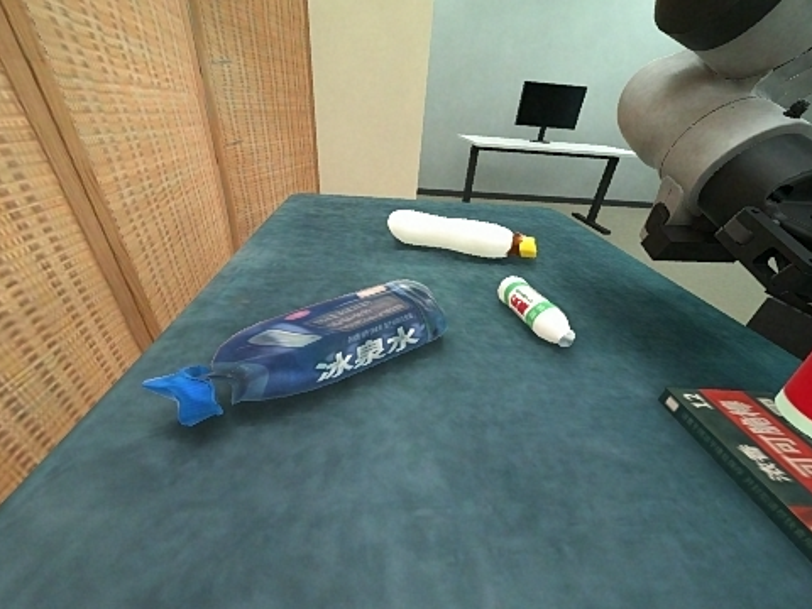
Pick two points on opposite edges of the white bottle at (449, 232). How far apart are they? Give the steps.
Actual span: about 22.7 cm
Opposite edges: (387, 222), (519, 245)
Apparent span = sqrt((519 - 387)^2 + (245 - 222)^2) = 134 px
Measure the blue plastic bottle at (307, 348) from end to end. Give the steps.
Actual span: about 20.6 cm
Opposite edges: (209, 380), (440, 306)
Apparent span = sqrt((440 - 209)^2 + (380 - 306)^2) = 243 px
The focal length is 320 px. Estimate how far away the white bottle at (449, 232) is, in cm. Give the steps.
Depth = focal length * actual span / apparent span = 320 * 22.7 / 134 = 54.2 cm
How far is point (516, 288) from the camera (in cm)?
40.7
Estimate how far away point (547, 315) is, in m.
0.359
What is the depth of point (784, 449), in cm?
24.8
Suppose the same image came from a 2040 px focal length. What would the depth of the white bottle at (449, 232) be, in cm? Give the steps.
Depth = focal length * actual span / apparent span = 2040 * 22.7 / 134 = 345.6 cm
